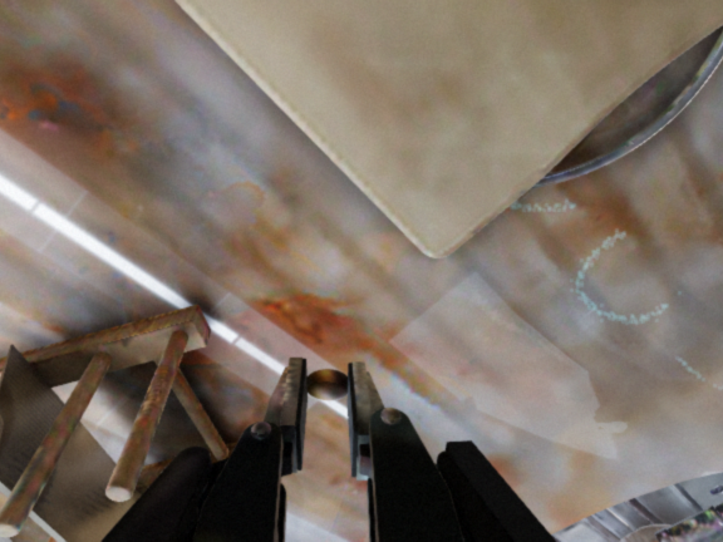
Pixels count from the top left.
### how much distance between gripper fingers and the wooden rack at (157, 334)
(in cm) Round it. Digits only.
11

